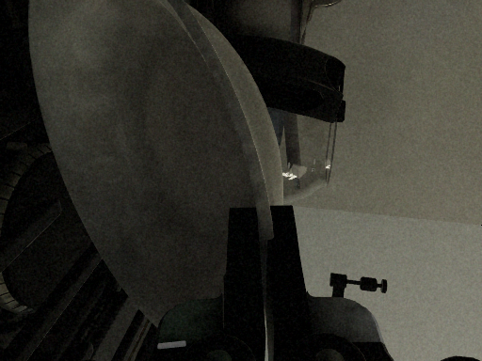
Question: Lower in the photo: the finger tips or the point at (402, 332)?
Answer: In the photo, the point at (402, 332) appears lower than the finger tips.

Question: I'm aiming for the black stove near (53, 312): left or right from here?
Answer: Left for the black stove near (53, 312).

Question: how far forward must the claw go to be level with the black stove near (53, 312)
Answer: The black stove near (53, 312): 2.3 in.

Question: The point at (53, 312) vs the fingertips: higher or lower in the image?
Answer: In the image, the point at (53, 312) appears lower than the fingertips.

